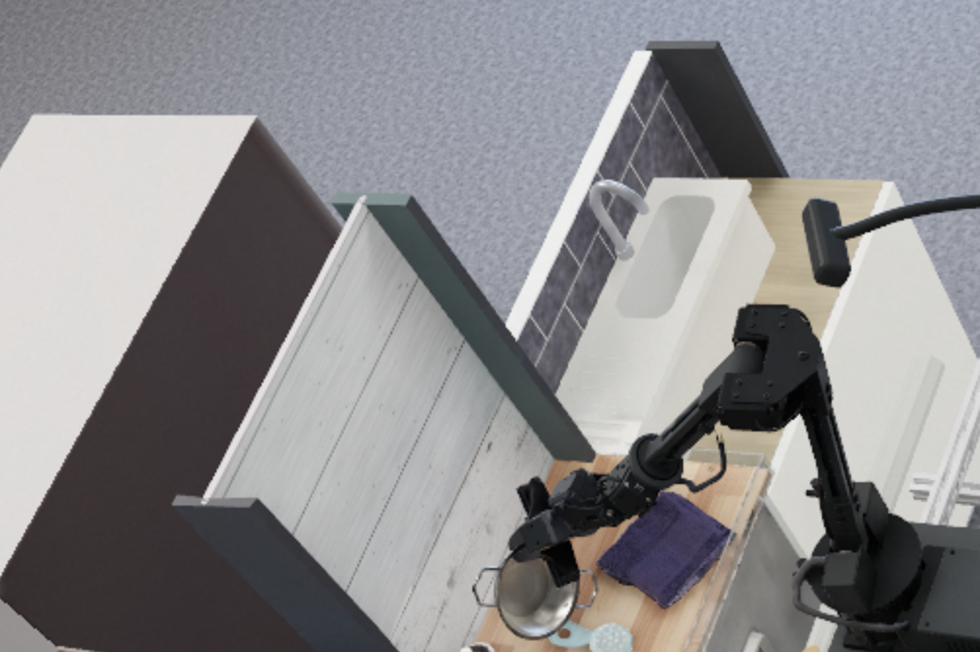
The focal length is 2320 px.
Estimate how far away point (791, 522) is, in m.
2.491
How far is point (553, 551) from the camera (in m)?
2.129
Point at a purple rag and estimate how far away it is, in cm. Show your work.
Position in the image: (680, 563)
Opposite edges: (638, 587), (695, 505)
Size in the image = √((695 − 638)² + (587 − 505)²) = 100 px
Real size ≈ 10.3 cm
Depth = focal length × real size ÷ size in the image = 2320 × 10.3 ÷ 100 = 239.0 cm
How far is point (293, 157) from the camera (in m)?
3.881
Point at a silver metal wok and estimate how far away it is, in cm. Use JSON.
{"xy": [528, 611], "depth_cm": 221.6}
